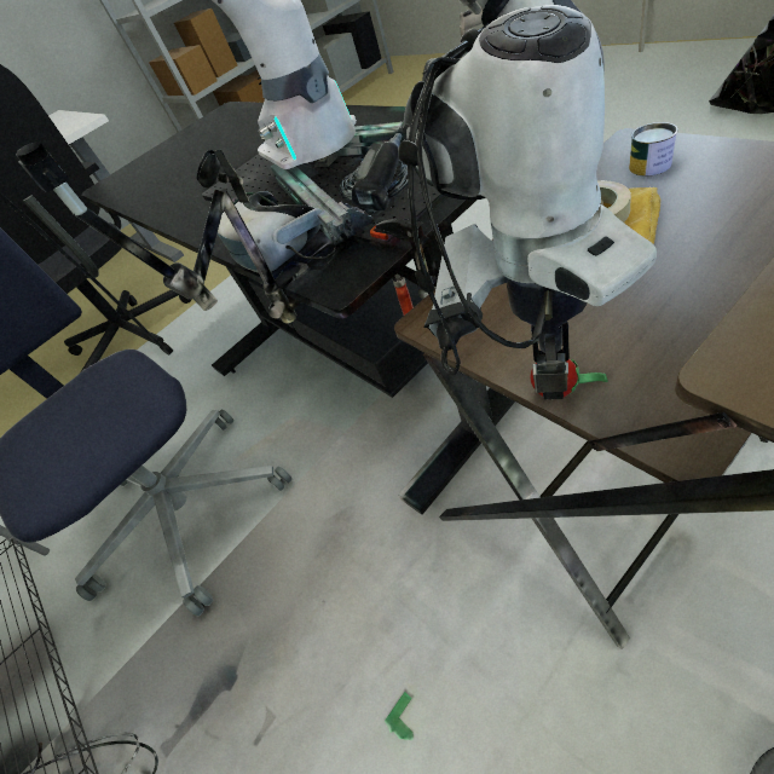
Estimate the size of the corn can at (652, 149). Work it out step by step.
True size ~ 8.7 cm
Endpoints: (651, 175), (655, 122)
Size in pixels = sqrt((655 - 651)**2 + (175 - 122)**2) = 53 px
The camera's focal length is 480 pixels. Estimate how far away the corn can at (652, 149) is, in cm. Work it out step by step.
Distance = focal length * true size / size in pixels = 480 * 8.7 / 53 = 78.8 cm
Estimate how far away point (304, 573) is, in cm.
127.9
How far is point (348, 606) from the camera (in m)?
1.190
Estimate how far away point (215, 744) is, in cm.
107.9
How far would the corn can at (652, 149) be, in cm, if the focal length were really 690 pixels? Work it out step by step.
Distance = focal length * true size / size in pixels = 690 * 8.7 / 53 = 113.3 cm
